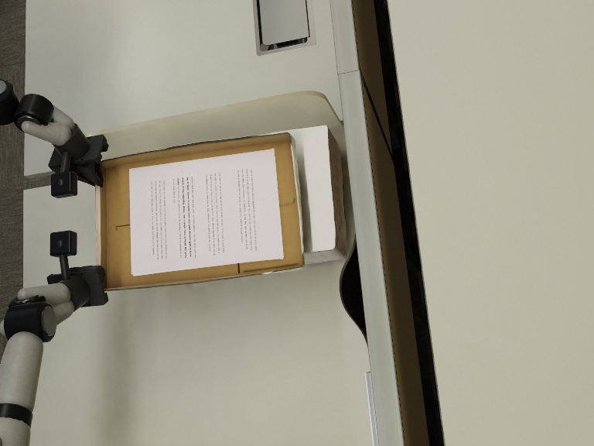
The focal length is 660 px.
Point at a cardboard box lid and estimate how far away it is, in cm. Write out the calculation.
Pixel: (107, 210)
Endpoints: (95, 224), (300, 200)
Size in pixels = sqrt((300 - 95)^2 + (224 - 200)^2) = 206 px
Real size ≈ 40.7 cm
Distance = focal length * real size / size in pixels = 660 * 40.7 / 206 = 130.4 cm
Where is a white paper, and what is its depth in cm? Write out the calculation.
Pixel: (189, 232)
Endpoints: (130, 220), (279, 203)
Size in pixels = sqrt((279 - 130)^2 + (220 - 203)^2) = 150 px
Real size ≈ 29.9 cm
Distance = focal length * real size / size in pixels = 660 * 29.9 / 150 = 131.6 cm
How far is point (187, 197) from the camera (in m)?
1.27
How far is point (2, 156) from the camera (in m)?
2.54
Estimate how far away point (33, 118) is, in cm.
114.0
